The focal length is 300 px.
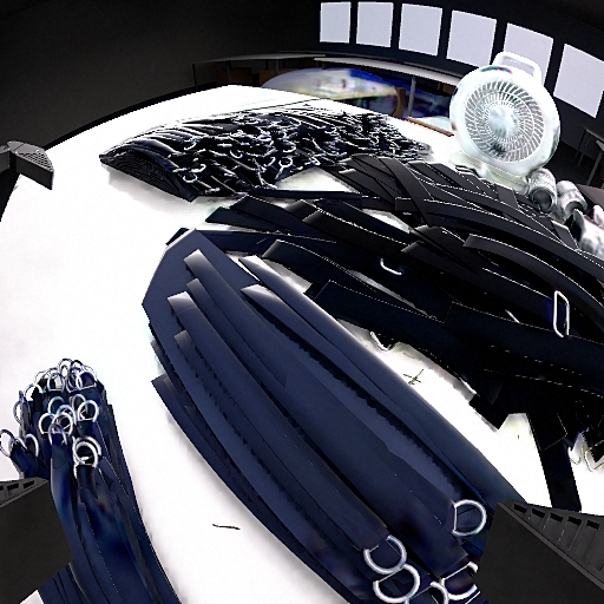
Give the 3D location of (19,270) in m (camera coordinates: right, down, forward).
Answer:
(-0.482, -0.053, 0.348)

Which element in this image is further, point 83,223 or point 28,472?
point 83,223

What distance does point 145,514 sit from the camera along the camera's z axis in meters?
0.164

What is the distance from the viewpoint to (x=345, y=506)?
0.391 feet

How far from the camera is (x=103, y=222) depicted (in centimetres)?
41.7

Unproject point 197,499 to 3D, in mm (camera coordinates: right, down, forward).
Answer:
(-77, 145, 178)

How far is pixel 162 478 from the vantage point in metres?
0.186

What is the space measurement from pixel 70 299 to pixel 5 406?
16.2 centimetres

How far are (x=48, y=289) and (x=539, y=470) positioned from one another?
23.86 inches

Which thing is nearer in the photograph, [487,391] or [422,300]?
[487,391]

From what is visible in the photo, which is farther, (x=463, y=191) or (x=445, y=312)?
(x=463, y=191)

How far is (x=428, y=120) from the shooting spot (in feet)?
3.180

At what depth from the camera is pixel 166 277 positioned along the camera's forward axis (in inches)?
10.98

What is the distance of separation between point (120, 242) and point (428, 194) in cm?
46.0

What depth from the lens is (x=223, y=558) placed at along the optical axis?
0.490 ft

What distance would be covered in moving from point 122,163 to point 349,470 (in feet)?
2.290

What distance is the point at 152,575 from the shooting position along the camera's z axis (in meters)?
0.120
